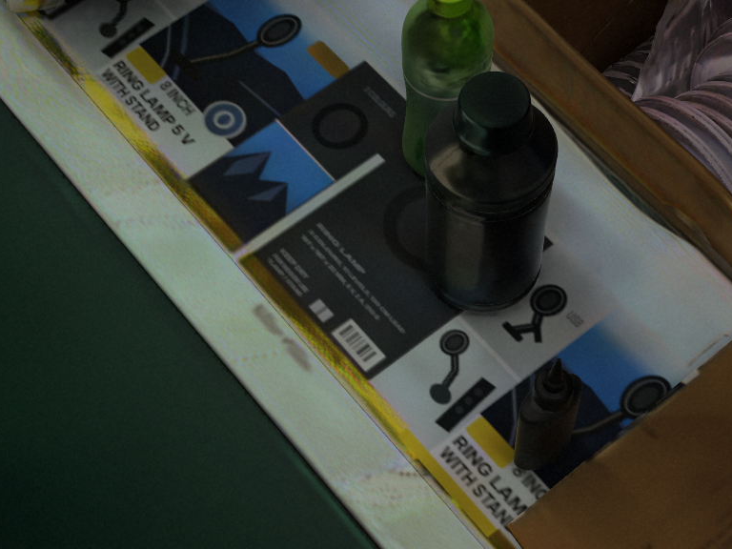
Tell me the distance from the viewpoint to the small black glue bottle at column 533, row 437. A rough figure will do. Roughly 97 cm.
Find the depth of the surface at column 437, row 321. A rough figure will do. Roughly 109 cm.
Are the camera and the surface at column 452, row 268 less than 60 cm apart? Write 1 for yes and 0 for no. 0
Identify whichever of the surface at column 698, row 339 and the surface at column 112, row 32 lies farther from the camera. The surface at column 112, row 32.
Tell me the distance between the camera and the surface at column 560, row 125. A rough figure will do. Roughly 117 cm.
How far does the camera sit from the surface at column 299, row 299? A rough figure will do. Roughly 110 cm.
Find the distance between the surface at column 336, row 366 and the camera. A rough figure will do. Roughly 108 cm.
